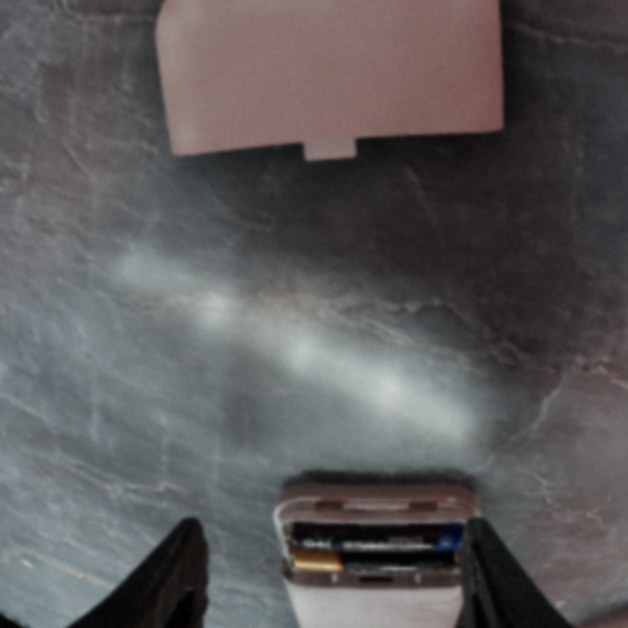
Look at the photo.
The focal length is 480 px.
How far is point (206, 455) beyond point (554, 252) as seen from the camera in centimeters? The extra depth of point (206, 455) over point (554, 252) is 3.9 centimetres.
In three-dimensional space, how far apart are point (194, 232) and point (206, 455) in centimeters? The Euclidean distance from point (194, 232) to point (206, 455) measures 6.1 centimetres.
How far away does point (194, 232) sit from the point where this was shot in centimeters? Point (194, 232) is at a depth of 8.8 centimetres.
For this image, is the camera closer to point (562, 45) or not, when compared with point (162, 220)? Yep
Measure point (554, 252) to point (562, 45), straight line. In centimeters, please. Point (554, 252) and point (562, 45) sit about 3.8 centimetres from each other.
how far away is point (347, 508) from the camera in this shot
In centimeters, please. Point (347, 508) has a depth from the camera of 11.1 centimetres.
Point (568, 459) is less than 7.4 centimetres from camera, true? Nope
